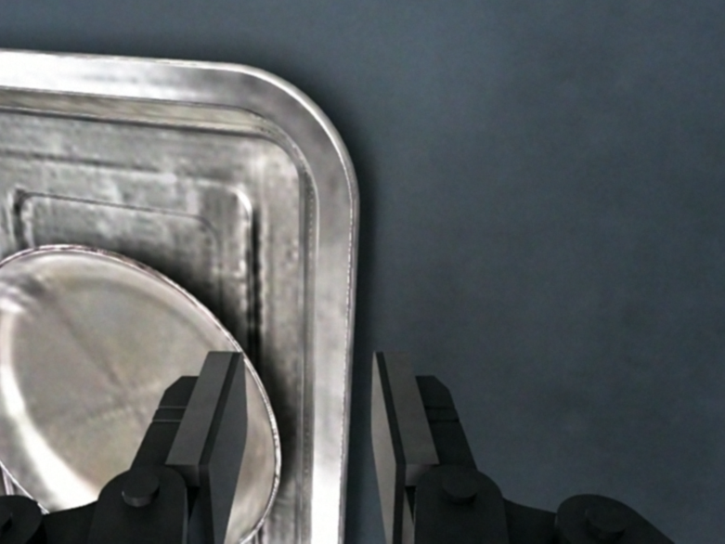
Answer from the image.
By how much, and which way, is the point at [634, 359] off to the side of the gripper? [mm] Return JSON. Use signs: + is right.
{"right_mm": 90}
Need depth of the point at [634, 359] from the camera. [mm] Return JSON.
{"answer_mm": 181}
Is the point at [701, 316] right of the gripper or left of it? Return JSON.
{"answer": "right"}
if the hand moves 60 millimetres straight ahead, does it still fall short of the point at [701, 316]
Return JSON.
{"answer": false}
